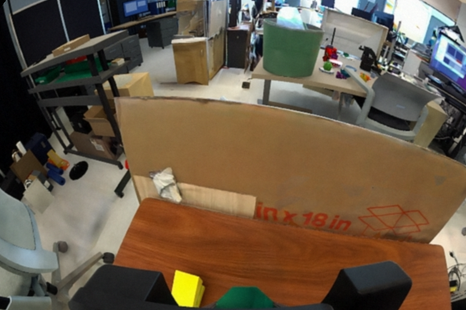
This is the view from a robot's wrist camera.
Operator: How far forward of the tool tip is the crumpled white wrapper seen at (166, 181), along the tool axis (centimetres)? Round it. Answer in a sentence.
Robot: Only counting the approach direction, the crumpled white wrapper seen at (166, 181) is forward of the fingertip plane by 20 centimetres.
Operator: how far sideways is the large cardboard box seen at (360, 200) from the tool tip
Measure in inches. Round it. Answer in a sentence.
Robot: Seen from the wrist camera, the large cardboard box seen at (360, 200) is offset from the fingertips by 7 inches to the right.
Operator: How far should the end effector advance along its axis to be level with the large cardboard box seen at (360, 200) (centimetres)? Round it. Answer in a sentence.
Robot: Measured along the approach axis, the fingertips are short of the large cardboard box seen at (360, 200) by 15 centimetres.
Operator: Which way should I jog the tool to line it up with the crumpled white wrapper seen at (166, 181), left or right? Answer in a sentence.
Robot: To bring the tool in line with the crumpled white wrapper seen at (166, 181), nudge it left.
